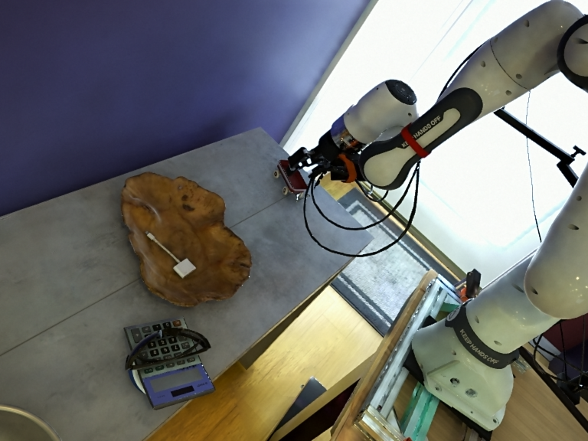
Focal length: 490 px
Is the calculator at pixel <181, 388> at less than 100 centimeters from the camera?
=> yes
Is the white adapter at pixel <184, 272> at less than 200 centimeters from the camera?
=> yes
Is the black sunglasses at pixel <180, 331> at less than 200 centimeters from the camera?
=> yes
Is the point at <523, 375> at less than 300 centimeters from the camera?
=> yes
